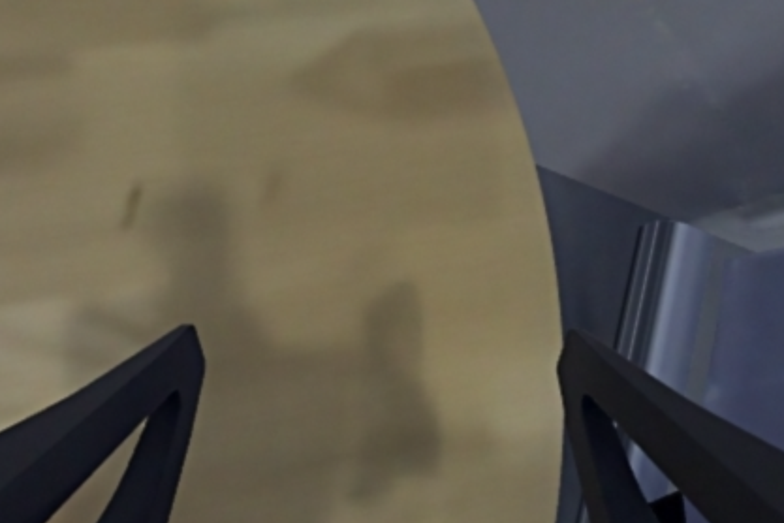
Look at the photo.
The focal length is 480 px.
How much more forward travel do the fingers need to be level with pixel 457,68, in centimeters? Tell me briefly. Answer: Along the tool axis, pixel 457,68 sits beyond the tool tip by 16 cm.
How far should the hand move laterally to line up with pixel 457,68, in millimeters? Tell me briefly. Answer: The off-center distance of pixel 457,68 from the gripper centerline is 35 mm right.
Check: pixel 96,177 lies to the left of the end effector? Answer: yep
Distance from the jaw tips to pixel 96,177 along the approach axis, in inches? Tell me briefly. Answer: For the fingertips to be even with pixel 96,177, the arm must advance 4 in.
